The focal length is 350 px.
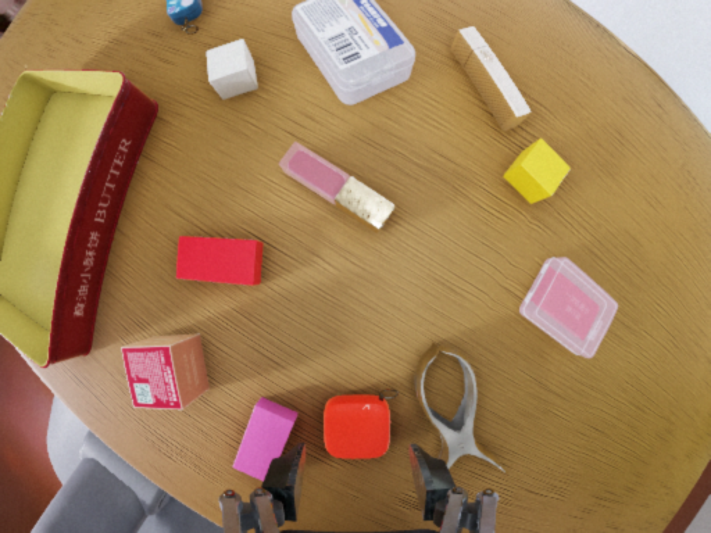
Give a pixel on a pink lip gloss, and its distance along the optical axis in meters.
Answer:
(302, 163), 0.221 meters

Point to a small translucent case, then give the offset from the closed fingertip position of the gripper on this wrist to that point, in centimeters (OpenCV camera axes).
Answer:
(576, 303), offset (15.7, -8.3, 2.2)

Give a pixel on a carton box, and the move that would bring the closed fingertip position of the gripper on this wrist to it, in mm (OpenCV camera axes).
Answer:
[178, 375], offset (-116, -39, 5)

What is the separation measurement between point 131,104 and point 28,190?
178 mm

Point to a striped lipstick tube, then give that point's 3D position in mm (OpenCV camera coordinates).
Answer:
(500, 83), at (105, -132, 214)

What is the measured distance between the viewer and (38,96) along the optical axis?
0.744 ft

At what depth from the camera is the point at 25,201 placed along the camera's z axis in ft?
0.793

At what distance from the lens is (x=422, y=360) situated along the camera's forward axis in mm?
229

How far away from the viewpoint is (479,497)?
11.8 centimetres

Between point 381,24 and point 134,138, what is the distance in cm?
20.9

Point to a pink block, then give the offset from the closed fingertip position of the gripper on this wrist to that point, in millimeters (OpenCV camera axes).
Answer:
[257, 443], offset (-72, 18, 29)

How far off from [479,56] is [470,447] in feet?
0.937

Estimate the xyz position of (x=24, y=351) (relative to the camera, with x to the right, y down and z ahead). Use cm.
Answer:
(-27.0, 7.0, 18.6)

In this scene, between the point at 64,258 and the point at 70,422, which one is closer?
the point at 64,258

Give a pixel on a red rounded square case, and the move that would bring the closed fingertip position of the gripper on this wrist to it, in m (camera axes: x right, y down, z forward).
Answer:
(360, 432), offset (0.002, 0.004, 0.027)

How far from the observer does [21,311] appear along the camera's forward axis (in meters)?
0.240

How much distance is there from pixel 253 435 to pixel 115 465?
1.689ft

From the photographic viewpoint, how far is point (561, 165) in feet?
0.686

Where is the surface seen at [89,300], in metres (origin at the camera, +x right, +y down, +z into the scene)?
(-0.220, 0.028, 0.228)

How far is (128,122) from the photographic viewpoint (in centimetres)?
21.3

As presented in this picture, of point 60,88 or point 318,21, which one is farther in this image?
point 60,88

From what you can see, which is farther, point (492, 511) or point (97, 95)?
point (97, 95)

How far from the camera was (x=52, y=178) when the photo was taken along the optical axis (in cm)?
24.2
